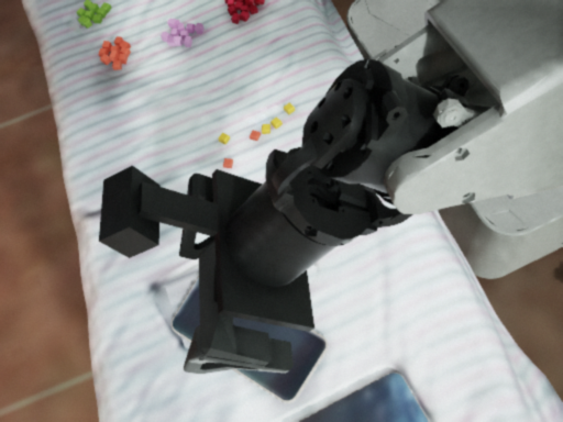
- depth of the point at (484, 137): 28 cm.
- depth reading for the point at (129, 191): 35 cm.
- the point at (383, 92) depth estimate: 29 cm.
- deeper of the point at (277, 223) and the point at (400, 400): The point at (400, 400).
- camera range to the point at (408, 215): 36 cm.
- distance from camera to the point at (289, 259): 37 cm.
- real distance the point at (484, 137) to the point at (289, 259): 14 cm.
